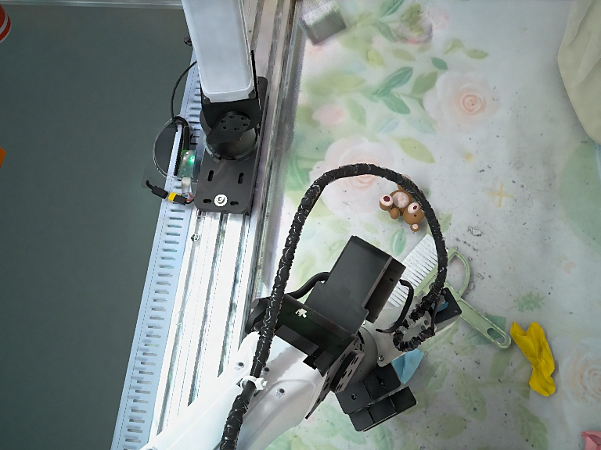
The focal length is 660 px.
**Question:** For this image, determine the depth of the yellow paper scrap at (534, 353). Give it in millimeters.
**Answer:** It's about 739 mm away.

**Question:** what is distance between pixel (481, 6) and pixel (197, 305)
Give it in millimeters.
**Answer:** roughly 575 mm

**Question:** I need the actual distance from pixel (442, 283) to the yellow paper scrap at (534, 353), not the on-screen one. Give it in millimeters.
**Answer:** Estimated: 205 mm.

